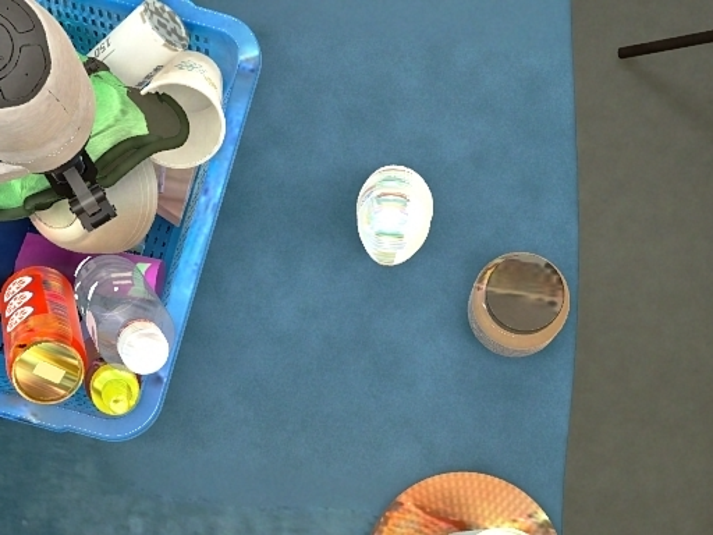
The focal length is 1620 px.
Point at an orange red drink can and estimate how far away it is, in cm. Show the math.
Location: (49, 328)
Edge pixels: (4, 341), (80, 328)
Size in pixels = sqrt((80 - 4)^2 + (341 - 328)^2) = 77 px
Actual size: about 5.8 cm
Depth = focal length * actual size / size in pixels = 1620 * 5.8 / 77 = 122.0 cm
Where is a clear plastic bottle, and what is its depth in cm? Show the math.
Location: (103, 289)
Edge pixels: (87, 328), (154, 291)
Size in pixels = sqrt((154 - 87)^2 + (328 - 291)^2) = 77 px
Actual size: about 5.7 cm
Depth = focal length * actual size / size in pixels = 1620 * 5.7 / 77 = 119.9 cm
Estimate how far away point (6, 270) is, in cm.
134.9
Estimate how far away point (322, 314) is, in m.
1.364
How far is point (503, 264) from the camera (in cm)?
127.7
